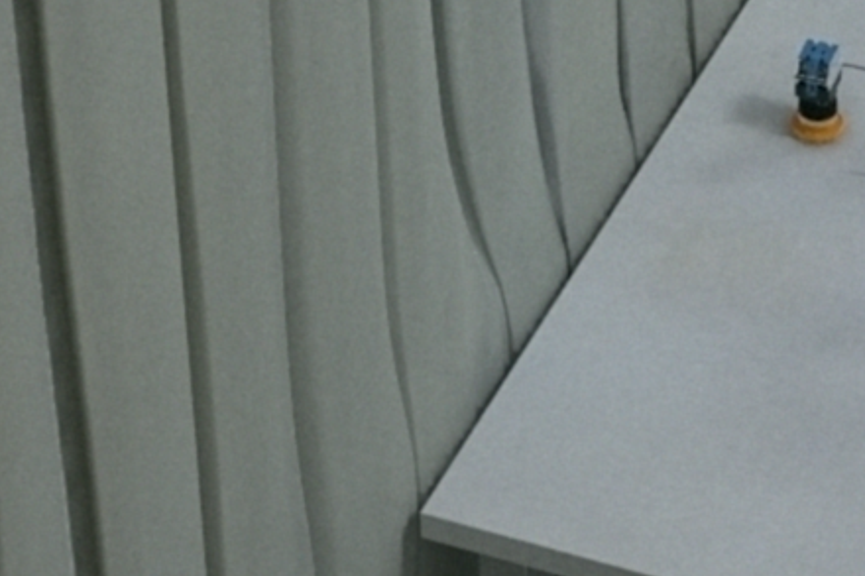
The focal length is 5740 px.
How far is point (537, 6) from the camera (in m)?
4.185
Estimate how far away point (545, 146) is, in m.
4.271
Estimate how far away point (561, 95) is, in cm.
426.0
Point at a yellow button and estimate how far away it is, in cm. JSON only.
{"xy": [808, 61], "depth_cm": 442.0}
